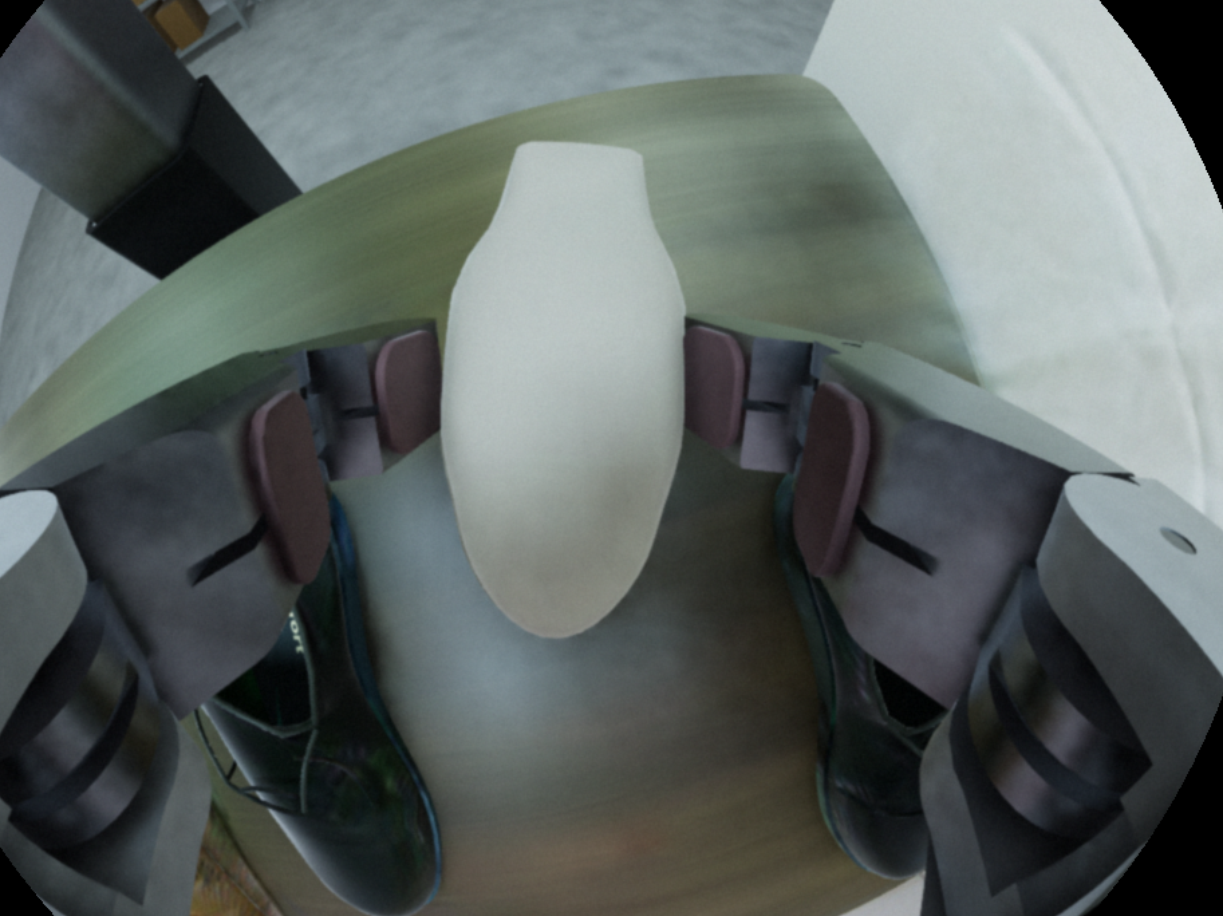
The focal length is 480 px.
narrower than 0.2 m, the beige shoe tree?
Yes
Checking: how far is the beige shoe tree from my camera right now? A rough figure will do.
0.11 m
